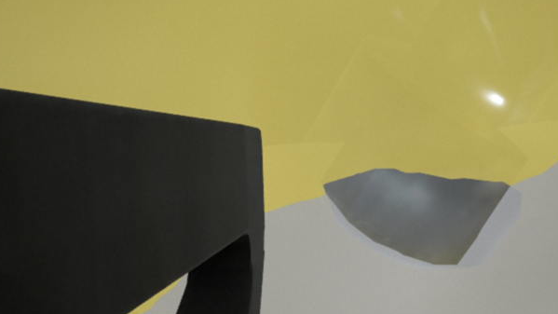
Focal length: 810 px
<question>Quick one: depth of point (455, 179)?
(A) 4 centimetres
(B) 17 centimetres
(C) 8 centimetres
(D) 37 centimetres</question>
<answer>C</answer>
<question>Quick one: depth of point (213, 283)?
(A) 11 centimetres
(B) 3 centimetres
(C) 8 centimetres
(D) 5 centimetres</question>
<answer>C</answer>
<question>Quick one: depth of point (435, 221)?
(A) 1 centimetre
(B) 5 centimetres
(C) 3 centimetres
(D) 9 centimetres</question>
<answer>D</answer>
